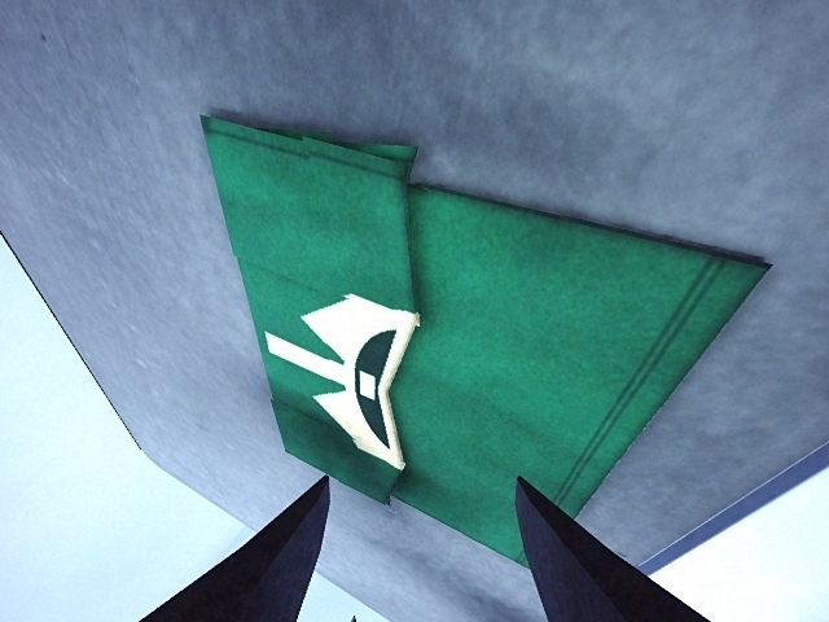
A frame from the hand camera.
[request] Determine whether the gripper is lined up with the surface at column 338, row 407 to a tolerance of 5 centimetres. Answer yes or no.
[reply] no
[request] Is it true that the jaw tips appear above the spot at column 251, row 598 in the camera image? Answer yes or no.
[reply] Yes.
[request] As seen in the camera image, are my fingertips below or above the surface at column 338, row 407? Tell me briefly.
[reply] In the camera image, the fingertips are below the surface at column 338, row 407.
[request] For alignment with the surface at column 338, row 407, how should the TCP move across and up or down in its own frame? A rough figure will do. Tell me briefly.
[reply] You'd move 7 centimetres to the left and 7 centimetres down.
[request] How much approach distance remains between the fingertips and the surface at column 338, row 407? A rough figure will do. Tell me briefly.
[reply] About 18 centimetres, forward only.
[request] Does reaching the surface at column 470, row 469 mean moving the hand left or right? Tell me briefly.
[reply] Right, judging by the image.
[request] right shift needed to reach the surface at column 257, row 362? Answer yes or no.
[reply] no
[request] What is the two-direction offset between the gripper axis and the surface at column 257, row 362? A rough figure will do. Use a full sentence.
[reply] The gripper should go 15 centimetres to the left and 5 centimetres down.
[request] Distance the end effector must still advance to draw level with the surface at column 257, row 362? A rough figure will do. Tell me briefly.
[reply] Approximately 23 centimetres.
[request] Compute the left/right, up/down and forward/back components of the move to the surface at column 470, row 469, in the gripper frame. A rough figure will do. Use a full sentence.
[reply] It's 4 centimetres to the right, 10 centimetres down and 14 centimetres forward in the gripper's frame.
